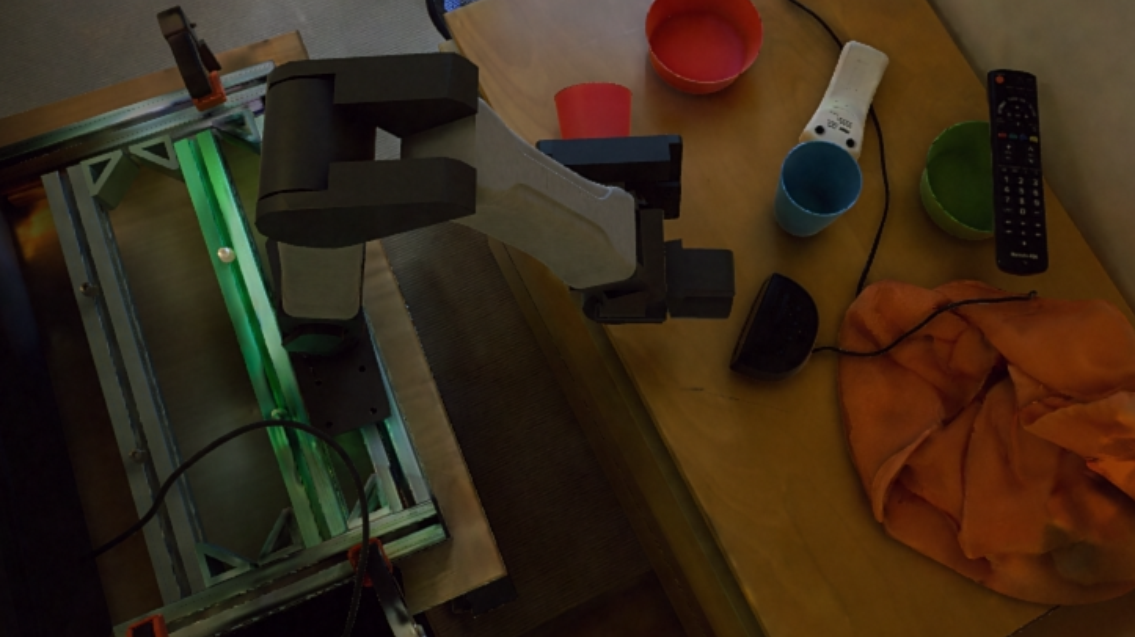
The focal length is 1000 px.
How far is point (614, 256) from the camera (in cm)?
67.6
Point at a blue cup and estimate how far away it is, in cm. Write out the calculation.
Pixel: (815, 165)
Edge pixels: (777, 221), (847, 151)
Apparent size = √((847 - 777)² + (221 - 151)²) = 99 px
Real size ≈ 9.8 cm
Depth = focal length · real size / apparent size = 1000 · 9.8 / 99 = 99.0 cm
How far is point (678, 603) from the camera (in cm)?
146.8
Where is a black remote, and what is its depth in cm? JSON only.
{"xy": [1013, 209], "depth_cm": 94.1}
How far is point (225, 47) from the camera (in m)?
1.83
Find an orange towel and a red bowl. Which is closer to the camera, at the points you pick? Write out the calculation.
Orange towel: at (1065, 495), depth ≈ 85.3 cm
Red bowl: at (683, 44), depth ≈ 104.4 cm
Comparison: 85.3 < 104.4
Answer: orange towel
